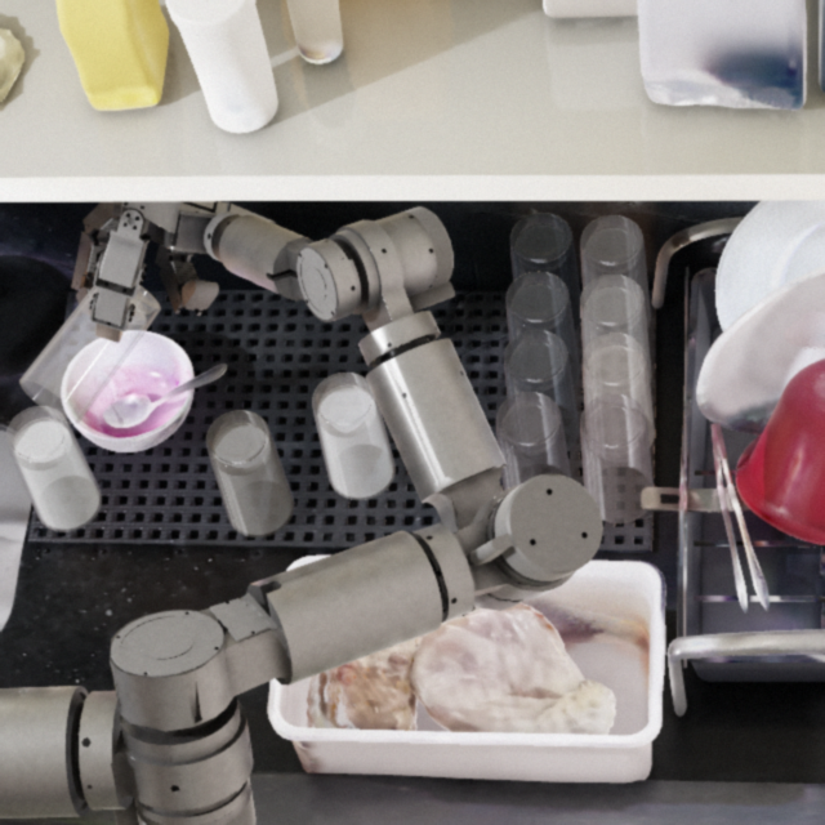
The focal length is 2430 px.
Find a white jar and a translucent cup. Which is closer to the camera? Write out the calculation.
White jar: pixel (228, 23), depth ~ 170.6 cm
Translucent cup: pixel (347, 450), depth ~ 217.6 cm
Comparison: 170.6 < 217.6
Closer to the camera: white jar
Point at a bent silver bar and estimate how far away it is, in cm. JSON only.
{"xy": [713, 646], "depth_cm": 199.3}
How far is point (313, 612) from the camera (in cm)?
170.9
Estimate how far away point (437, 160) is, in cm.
178.1
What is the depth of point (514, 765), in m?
2.040
